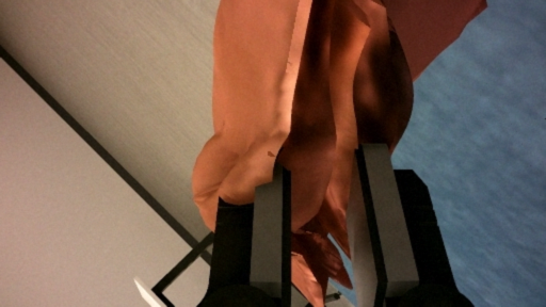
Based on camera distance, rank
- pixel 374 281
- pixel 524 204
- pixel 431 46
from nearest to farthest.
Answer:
pixel 374 281
pixel 431 46
pixel 524 204

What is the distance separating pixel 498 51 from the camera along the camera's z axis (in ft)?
1.20

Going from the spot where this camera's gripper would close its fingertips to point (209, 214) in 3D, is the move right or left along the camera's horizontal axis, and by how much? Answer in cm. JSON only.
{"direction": "left", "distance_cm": 2.2}

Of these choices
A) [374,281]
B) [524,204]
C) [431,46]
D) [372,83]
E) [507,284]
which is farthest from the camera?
[507,284]

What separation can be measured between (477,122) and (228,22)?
336mm

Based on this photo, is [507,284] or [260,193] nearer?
[260,193]

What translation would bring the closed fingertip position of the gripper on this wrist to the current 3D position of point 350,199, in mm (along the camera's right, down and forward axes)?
(6, 0, 3)

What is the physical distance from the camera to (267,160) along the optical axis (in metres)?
0.12

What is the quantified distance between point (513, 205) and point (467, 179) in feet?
0.12

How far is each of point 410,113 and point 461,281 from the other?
0.52 m

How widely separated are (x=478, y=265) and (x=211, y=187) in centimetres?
48.3

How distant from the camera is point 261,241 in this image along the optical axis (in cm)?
10.9

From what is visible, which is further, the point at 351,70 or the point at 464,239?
the point at 464,239

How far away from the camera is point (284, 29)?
11.2 cm

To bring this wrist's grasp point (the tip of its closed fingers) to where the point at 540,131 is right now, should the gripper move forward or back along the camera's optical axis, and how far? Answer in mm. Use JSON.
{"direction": "forward", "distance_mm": 255}

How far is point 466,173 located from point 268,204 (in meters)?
0.39

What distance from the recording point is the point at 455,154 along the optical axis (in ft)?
1.54

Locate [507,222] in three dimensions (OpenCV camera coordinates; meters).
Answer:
(0.174, 0.051, 0.482)

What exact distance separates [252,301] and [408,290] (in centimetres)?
2.4

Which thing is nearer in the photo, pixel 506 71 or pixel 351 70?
pixel 351 70

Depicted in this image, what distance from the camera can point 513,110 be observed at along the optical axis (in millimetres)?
392

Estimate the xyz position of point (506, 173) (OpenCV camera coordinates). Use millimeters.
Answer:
(158, 13, 441)

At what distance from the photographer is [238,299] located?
0.317 feet

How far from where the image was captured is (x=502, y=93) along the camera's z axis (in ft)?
1.27

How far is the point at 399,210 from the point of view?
114 millimetres

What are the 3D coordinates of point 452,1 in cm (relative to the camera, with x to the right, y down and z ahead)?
(4.9, -4.1, 17.7)

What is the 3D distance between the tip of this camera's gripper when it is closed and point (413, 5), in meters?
0.06
